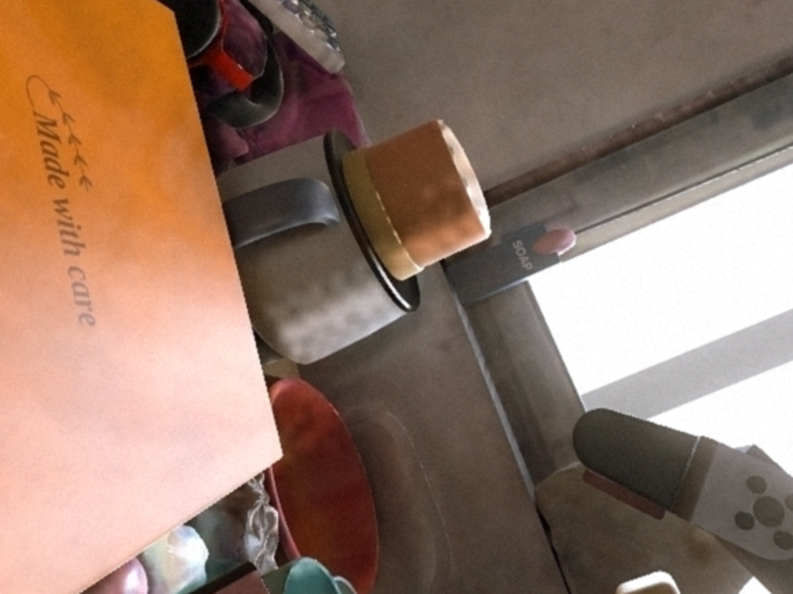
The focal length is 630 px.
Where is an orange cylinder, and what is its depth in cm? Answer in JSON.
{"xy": [437, 194], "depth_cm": 47.9}
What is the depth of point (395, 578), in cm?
58.0
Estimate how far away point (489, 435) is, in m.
0.61
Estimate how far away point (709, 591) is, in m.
0.52
